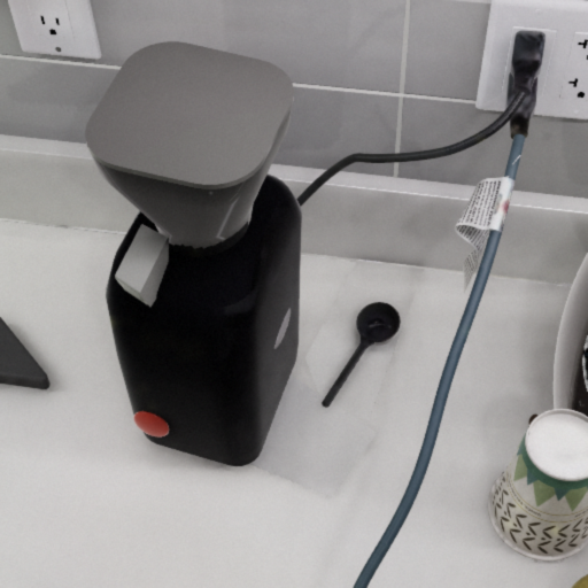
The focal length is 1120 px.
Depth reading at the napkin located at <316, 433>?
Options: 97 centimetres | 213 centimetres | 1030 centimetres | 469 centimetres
97 centimetres
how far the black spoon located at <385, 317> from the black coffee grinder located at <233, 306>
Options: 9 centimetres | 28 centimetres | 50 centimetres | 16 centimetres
28 centimetres
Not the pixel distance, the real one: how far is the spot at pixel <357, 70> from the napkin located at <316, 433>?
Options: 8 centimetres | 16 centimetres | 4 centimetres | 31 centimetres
31 centimetres
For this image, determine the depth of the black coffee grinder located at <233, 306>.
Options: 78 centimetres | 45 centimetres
78 centimetres
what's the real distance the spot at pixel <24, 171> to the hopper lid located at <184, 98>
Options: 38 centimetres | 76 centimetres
38 centimetres
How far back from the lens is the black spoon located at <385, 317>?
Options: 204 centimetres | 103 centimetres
103 centimetres
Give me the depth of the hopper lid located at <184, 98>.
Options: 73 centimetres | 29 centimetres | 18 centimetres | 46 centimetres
73 centimetres
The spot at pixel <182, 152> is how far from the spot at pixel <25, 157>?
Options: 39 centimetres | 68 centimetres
39 centimetres
